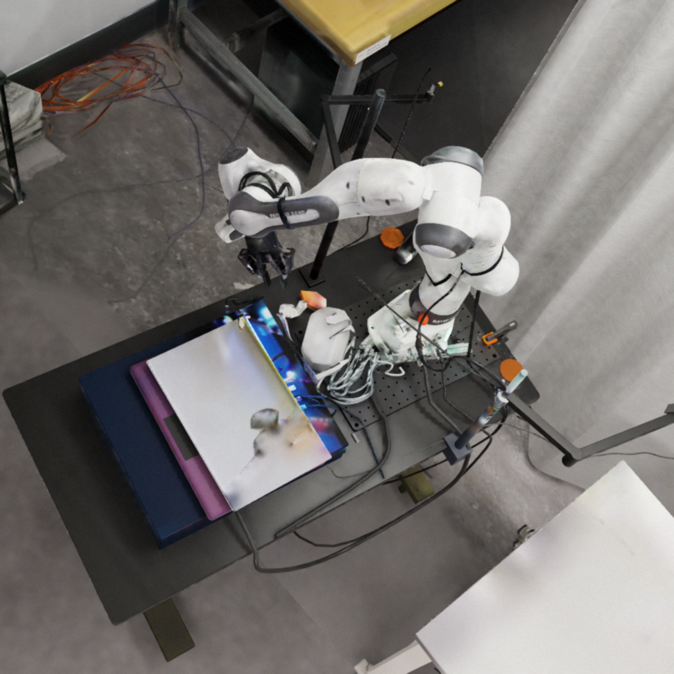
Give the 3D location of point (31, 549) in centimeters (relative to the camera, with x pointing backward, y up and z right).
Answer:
(-286.1, -64.0, -92.0)

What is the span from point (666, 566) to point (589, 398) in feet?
1.99

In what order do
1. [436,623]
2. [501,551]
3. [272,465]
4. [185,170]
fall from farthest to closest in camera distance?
[185,170], [501,551], [436,623], [272,465]

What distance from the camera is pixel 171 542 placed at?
2097mm

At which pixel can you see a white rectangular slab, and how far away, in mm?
(237, 382), 2167 mm

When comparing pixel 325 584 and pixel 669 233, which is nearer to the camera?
pixel 669 233

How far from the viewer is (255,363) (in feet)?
7.21

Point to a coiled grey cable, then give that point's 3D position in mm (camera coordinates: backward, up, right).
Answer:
(370, 386), at (-2346, -123, 82)

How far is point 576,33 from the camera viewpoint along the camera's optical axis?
7.049 feet

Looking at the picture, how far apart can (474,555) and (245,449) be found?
130.6cm

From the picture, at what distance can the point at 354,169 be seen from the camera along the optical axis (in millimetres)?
1818

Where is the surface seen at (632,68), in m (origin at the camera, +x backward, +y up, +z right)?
(-2.153, 0.609, 0.668)

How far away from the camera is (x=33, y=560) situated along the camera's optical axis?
9.347 feet

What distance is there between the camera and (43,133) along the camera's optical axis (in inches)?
137.34

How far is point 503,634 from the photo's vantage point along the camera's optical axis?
227.9cm

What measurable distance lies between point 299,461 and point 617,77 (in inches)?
45.45

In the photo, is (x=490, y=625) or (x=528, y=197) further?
(x=528, y=197)

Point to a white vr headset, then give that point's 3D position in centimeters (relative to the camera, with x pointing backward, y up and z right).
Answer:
(330,329), at (-231.3, 1.8, -1.7)

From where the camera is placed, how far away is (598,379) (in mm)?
2872

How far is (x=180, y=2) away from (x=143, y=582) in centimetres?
235.1
